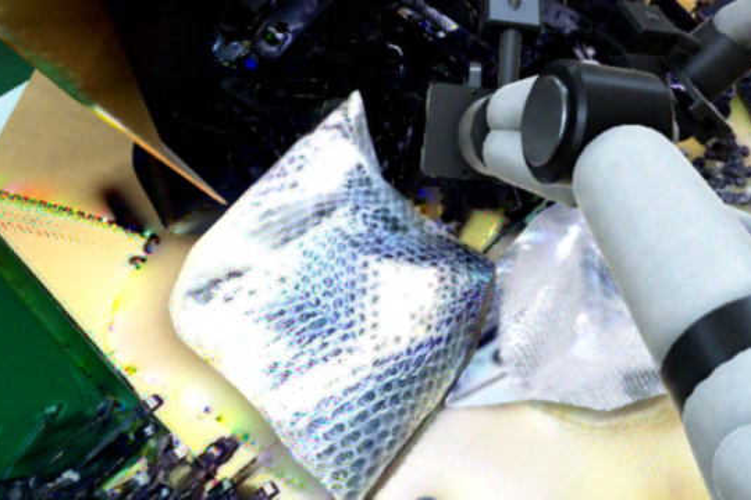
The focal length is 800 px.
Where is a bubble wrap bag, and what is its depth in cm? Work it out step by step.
Position in the image: (320, 231)
Edges: (247, 190), (442, 399)
Size in pixels = √((442 − 247)² + (399 − 190)²) = 286 px
True size ≈ 21.9 cm
Depth = focal length × true size ÷ size in pixels = 800 × 21.9 ÷ 286 = 61.3 cm
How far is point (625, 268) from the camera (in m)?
0.335
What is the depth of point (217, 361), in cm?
58.4
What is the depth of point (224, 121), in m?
0.689
